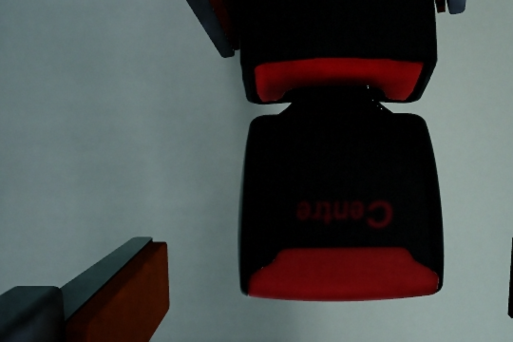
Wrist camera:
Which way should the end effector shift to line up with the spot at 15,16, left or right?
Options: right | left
left
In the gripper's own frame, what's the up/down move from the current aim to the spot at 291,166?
Up: 0.7in.
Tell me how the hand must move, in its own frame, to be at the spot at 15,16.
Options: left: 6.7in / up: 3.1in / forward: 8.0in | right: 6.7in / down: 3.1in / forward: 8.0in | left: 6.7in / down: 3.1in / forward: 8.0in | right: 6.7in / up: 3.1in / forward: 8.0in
left: 6.7in / up: 3.1in / forward: 8.0in
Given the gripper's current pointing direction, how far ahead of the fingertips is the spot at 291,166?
0.8in.
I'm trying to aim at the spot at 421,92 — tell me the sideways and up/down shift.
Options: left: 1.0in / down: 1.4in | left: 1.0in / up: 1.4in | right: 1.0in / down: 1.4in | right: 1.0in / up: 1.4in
right: 1.0in / up: 1.4in
